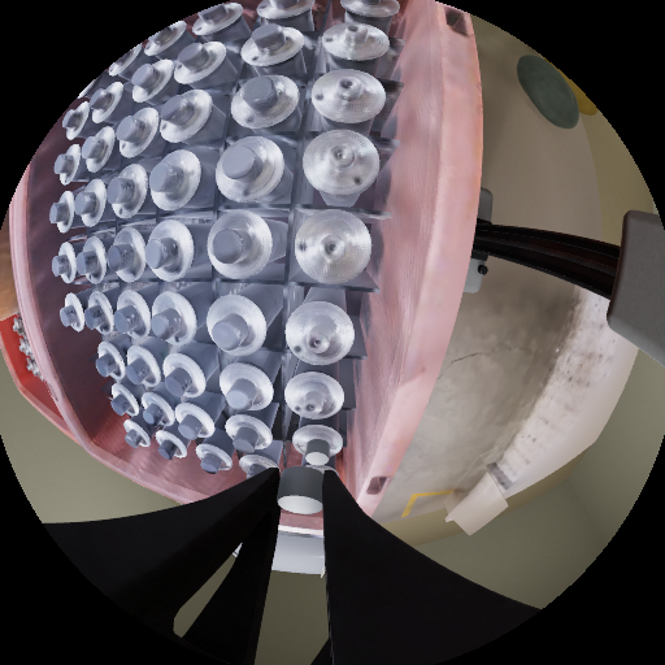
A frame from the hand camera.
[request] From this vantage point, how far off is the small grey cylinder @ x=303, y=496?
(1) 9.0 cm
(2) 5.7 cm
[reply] 2
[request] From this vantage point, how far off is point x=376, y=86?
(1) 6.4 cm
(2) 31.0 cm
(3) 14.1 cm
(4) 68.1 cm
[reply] 1
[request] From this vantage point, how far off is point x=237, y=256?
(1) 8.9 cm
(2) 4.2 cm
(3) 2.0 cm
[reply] 1
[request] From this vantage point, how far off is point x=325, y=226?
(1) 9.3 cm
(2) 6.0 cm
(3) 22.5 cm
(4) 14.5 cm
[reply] 1
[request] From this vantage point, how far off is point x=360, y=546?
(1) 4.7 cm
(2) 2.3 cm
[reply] 2
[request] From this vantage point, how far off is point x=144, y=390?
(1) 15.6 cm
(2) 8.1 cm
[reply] 1
